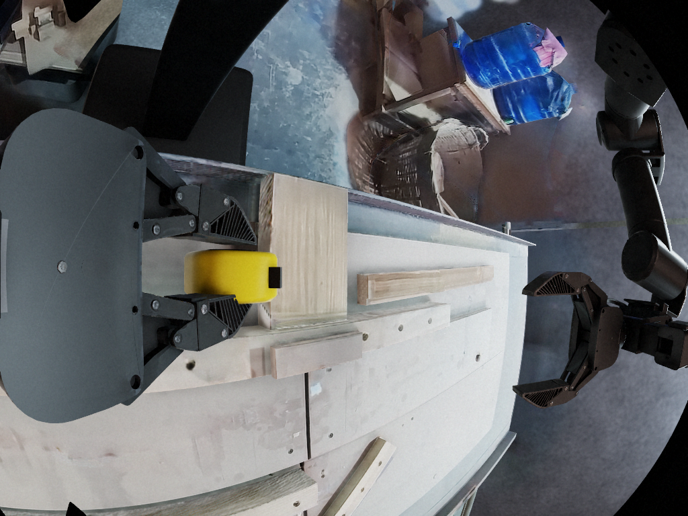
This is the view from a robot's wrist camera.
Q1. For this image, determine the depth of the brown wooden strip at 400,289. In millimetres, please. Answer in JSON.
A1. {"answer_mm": 378}

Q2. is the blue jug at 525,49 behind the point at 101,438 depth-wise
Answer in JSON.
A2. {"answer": true}

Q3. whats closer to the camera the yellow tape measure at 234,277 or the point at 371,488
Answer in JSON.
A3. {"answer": "yellow tape measure at 234,277"}

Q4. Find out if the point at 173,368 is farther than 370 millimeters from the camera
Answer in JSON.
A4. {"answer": false}

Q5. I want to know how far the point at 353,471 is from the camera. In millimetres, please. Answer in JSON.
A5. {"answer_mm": 345}

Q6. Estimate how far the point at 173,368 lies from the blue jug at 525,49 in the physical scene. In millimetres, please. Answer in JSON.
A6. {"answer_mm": 1454}

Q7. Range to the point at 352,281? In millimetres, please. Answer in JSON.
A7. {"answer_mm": 347}

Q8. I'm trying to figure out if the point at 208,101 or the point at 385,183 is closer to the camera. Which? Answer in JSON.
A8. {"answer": "point at 208,101"}

